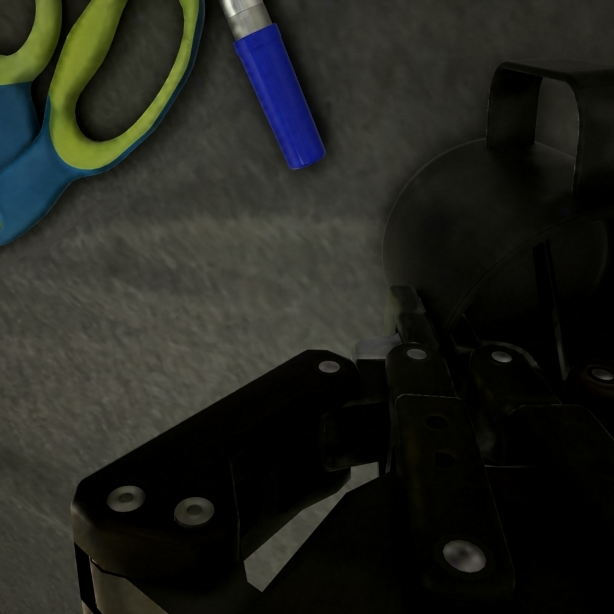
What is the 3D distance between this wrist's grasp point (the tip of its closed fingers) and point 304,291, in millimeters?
87

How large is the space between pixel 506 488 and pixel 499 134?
0.13m

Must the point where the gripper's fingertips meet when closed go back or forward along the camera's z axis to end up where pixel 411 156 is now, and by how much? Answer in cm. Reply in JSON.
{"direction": "forward", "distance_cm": 5.8}

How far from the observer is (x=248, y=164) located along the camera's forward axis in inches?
9.09

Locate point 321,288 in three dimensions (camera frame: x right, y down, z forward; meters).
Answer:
(0.006, -0.007, 0.252)

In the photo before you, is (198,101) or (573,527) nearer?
(573,527)

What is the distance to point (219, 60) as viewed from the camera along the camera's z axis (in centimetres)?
21.5

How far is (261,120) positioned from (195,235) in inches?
1.98

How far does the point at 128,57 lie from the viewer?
21.4cm

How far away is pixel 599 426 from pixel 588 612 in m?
0.03

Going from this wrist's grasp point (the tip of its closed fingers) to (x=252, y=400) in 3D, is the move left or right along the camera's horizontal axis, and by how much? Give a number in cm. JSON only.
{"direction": "left", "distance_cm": 4.0}

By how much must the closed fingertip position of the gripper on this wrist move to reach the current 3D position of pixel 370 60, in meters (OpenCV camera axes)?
(-0.008, -0.088, 0.043)

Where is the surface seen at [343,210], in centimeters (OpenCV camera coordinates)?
(1.4, -3.6, 23.3)

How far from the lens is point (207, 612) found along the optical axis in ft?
0.26

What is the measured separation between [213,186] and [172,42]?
5.1 cm

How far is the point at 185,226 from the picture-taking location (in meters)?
0.24

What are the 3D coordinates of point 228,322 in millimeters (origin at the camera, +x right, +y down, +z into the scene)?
(-33, 6, 258)

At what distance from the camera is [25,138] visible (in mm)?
215

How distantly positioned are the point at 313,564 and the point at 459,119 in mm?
185

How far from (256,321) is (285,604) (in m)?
0.19

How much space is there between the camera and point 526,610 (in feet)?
0.24

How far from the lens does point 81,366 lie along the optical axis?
267 millimetres

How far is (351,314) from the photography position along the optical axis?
255mm

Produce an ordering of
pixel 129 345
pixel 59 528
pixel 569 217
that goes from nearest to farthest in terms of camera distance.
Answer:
pixel 569 217
pixel 129 345
pixel 59 528

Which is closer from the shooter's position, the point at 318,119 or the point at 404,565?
the point at 404,565

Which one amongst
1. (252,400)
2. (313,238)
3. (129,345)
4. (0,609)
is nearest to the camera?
(252,400)

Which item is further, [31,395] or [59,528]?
[59,528]
